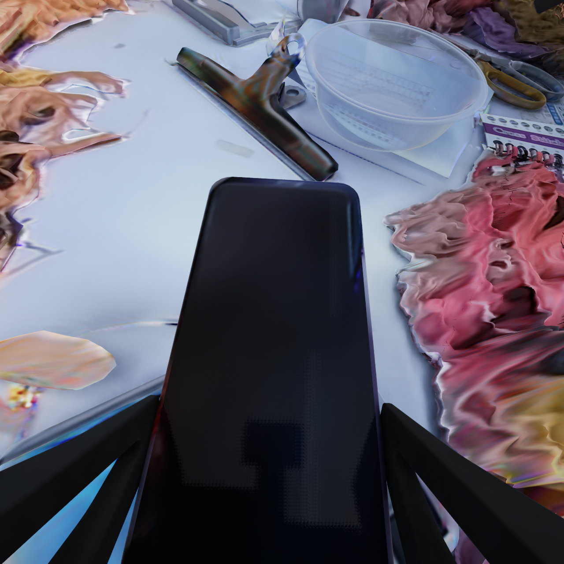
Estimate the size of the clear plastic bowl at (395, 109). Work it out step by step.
Actual size ≈ 18.2 cm
Edges: (316, 102), (471, 58)
Apparent size = √((471 - 316)² + (102 - 58)²) = 161 px
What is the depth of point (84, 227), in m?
0.274
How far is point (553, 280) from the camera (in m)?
0.213
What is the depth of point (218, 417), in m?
0.103
